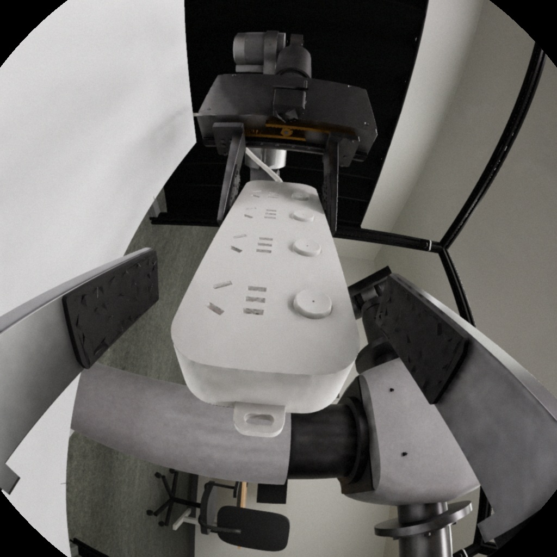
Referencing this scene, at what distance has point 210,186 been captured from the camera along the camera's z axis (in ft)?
4.765

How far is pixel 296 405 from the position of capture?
80mm

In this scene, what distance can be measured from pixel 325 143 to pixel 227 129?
0.301ft

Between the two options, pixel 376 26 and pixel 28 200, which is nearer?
pixel 28 200

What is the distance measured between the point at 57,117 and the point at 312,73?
1146mm

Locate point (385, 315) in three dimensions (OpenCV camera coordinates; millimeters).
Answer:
(43, 15, 91)

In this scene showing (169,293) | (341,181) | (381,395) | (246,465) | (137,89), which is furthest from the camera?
(169,293)

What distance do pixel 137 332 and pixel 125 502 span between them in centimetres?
122.2

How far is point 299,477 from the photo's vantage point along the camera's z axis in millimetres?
281

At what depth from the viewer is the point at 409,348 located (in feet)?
0.224

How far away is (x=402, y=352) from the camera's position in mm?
72

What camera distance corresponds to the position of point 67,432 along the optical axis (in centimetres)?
13.9

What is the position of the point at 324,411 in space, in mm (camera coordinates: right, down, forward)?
(73, 212, 339)

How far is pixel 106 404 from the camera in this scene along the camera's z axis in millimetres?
276

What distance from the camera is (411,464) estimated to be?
0.230 meters

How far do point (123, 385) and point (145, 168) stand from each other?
0.339 m

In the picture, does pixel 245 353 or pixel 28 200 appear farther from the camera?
pixel 28 200
